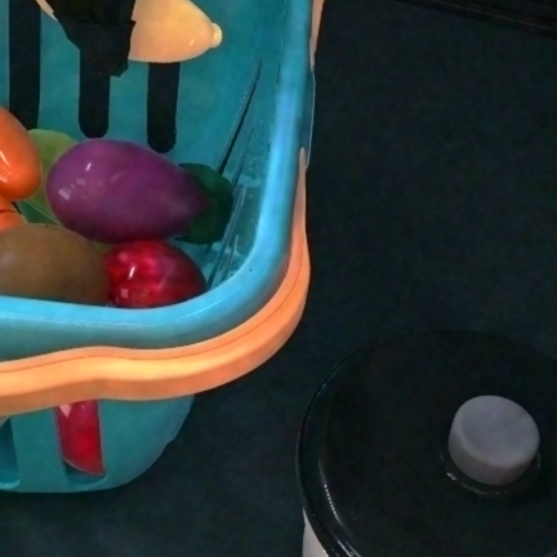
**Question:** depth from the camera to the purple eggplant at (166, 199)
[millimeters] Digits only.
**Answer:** 457

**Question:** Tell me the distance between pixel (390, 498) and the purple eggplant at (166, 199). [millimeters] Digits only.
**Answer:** 153

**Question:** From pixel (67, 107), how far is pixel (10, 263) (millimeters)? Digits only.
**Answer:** 162

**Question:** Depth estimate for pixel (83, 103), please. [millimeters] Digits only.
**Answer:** 592

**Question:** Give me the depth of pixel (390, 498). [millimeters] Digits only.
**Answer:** 365

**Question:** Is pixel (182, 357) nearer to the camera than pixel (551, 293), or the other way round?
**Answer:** pixel (182, 357)

